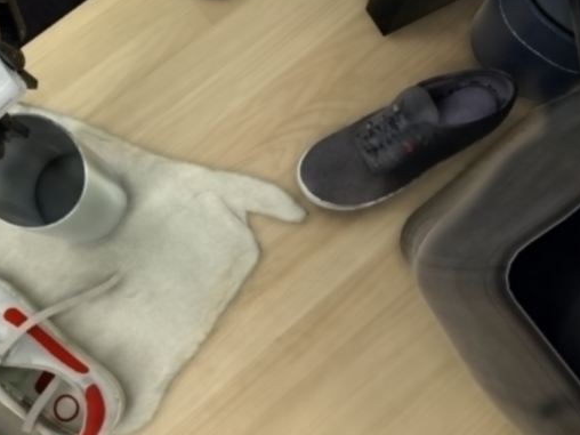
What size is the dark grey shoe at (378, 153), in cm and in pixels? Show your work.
Physical span ≈ 22.2 cm
Endpoints: (307, 196), (511, 76)
Span in the image = √((511 - 307)² + (196 - 76)²) = 237 px
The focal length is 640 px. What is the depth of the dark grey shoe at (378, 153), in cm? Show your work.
Distance = focal length × physical span / span in the image = 640 × 22.2 / 237 = 59.9 cm
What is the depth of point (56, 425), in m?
0.583
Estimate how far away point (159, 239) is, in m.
0.637
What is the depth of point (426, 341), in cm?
63.0
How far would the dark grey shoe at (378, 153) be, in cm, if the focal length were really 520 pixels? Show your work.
Distance = focal length × physical span / span in the image = 520 × 22.2 / 237 = 48.7 cm
